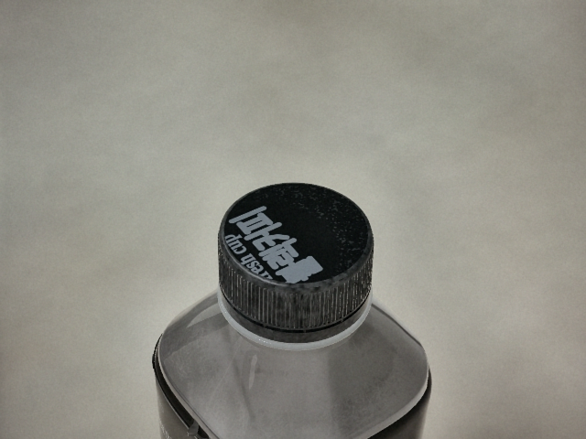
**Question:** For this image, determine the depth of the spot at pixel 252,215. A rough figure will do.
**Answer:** Its depth is about 38 centimeters.

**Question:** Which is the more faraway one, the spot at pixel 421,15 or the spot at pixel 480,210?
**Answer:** The more distant is the spot at pixel 421,15.

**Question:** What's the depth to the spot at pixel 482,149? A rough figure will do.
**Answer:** Its depth is about 66 centimeters.

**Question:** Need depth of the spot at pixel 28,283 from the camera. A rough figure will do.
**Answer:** Around 60 centimeters.

